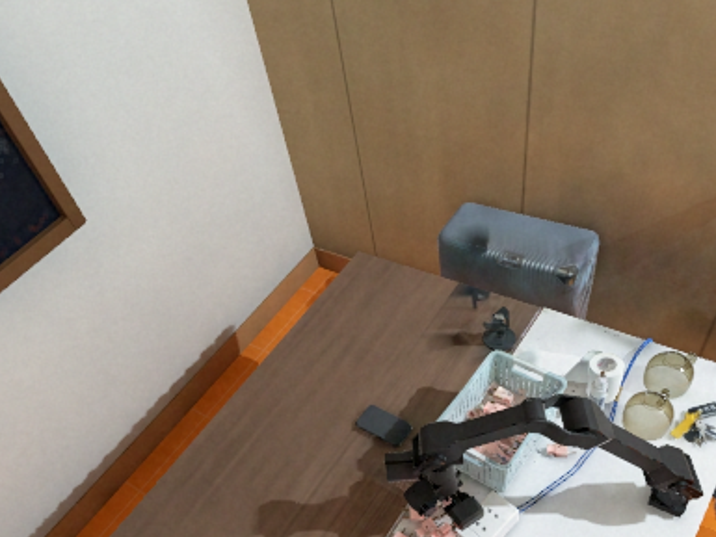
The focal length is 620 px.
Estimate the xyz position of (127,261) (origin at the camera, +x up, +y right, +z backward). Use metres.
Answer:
(0.014, -0.775, -2.057)

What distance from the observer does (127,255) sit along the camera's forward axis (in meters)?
2.052

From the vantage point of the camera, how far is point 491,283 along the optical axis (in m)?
2.089

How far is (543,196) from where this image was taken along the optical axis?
6.756ft

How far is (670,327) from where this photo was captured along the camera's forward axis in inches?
82.62

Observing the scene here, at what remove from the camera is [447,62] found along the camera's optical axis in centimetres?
196.2

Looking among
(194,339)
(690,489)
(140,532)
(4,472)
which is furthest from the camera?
(194,339)

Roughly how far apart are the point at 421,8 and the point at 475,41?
0.183 meters

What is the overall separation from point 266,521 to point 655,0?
148.7 cm

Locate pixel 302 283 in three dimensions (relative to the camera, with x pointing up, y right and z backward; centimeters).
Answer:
(-8.8, -27.1, -293.8)

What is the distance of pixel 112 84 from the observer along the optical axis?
187.7 centimetres

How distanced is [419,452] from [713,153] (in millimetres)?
1157

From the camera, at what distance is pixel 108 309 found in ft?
6.675

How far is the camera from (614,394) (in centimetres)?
139.3

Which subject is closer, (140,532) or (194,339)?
(140,532)

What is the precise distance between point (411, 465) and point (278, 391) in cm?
58.1

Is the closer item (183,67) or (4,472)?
(4,472)
